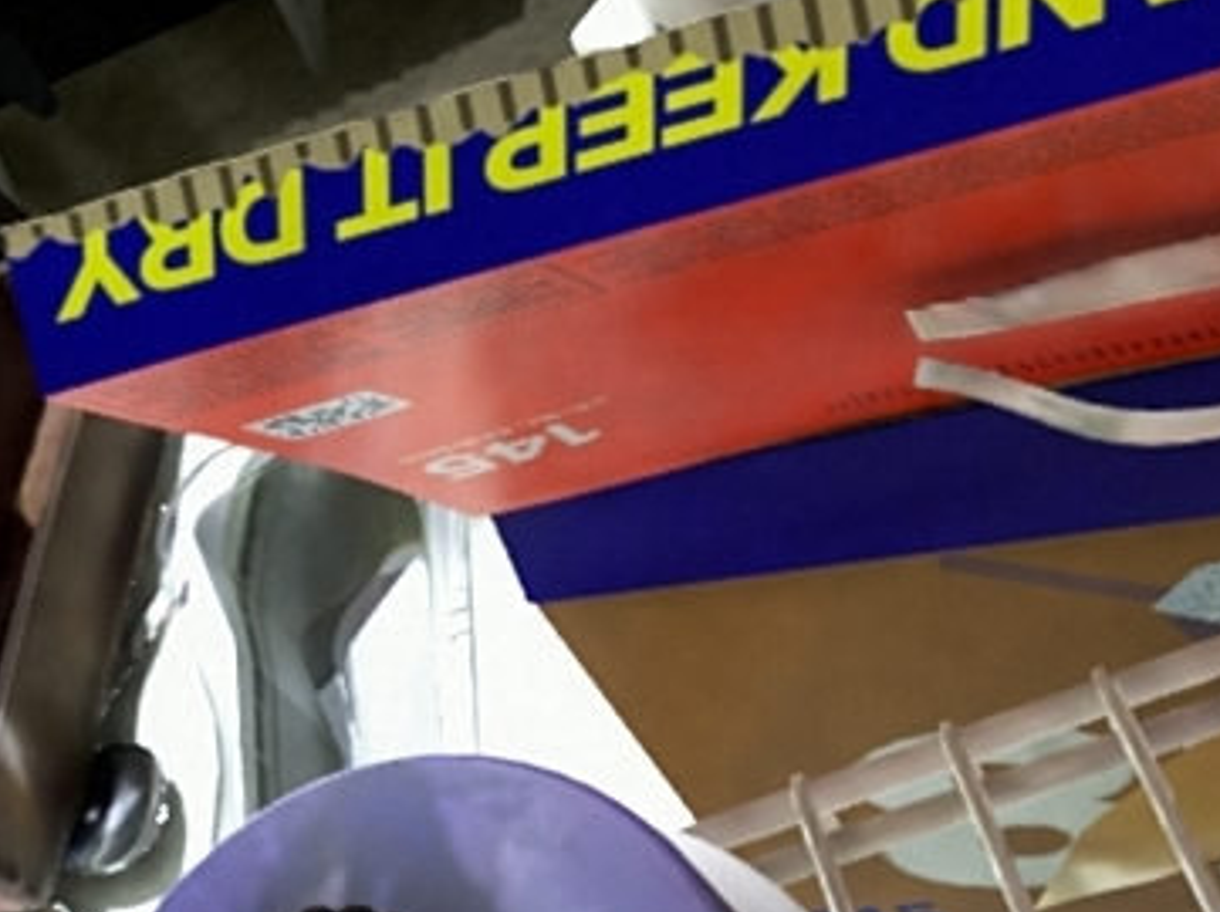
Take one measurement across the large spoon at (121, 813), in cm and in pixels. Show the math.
Actual size ≈ 5.2 cm
Edge pixels: (104, 874), (141, 743)
Apparent size = √((141 − 104)² + (874 − 743)²) = 136 px
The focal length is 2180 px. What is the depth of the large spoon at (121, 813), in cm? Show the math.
Depth = focal length × actual size ÷ apparent size = 2180 × 5.2 ÷ 136 = 83.4 cm
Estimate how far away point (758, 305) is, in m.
0.336
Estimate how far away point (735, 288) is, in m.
0.323
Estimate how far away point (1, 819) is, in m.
0.759
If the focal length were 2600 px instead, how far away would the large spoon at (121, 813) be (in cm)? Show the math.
Depth = focal length × actual size ÷ apparent size = 2600 × 5.2 ÷ 136 = 99.4 cm
